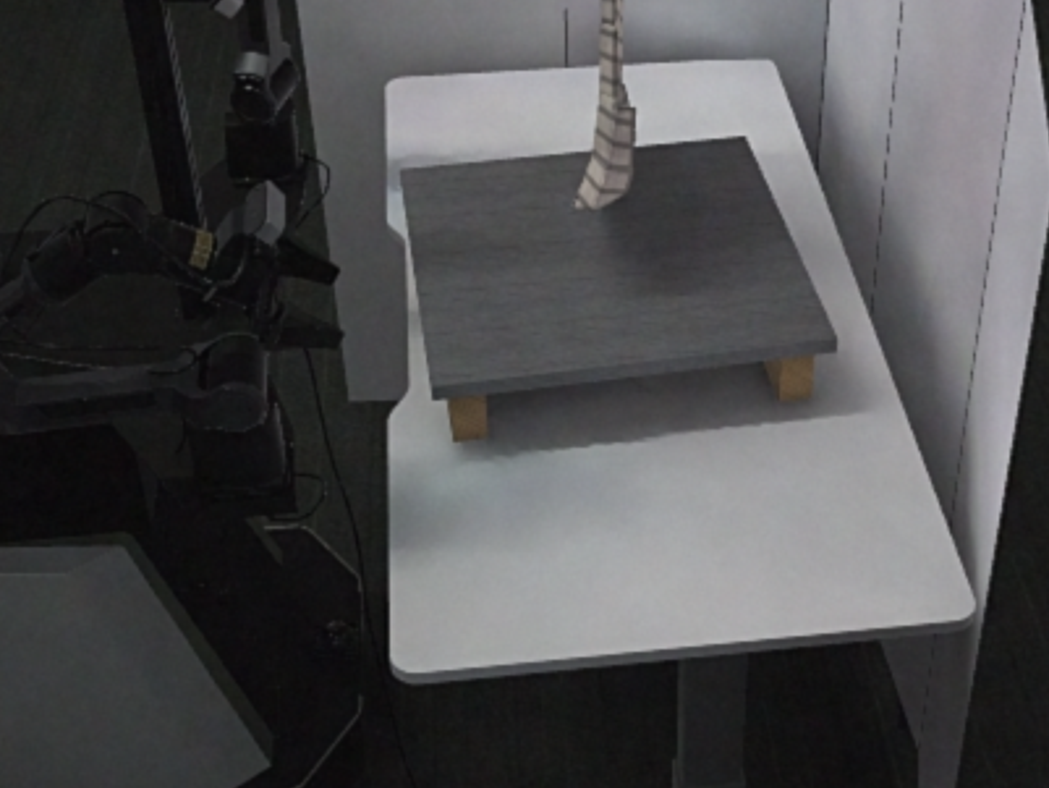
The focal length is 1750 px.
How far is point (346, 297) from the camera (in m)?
2.960
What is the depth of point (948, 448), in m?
2.207
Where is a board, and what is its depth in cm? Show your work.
Pixel: (736, 297)
Opposite edges: (419, 306), (800, 259)
Size in pixels = √((800 - 419)² + (306 - 259)²) = 384 px
Real size ≈ 46.1 cm
Depth = focal length × real size / size in pixels = 1750 × 46.1 / 384 = 210.1 cm
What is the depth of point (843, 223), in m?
2.687
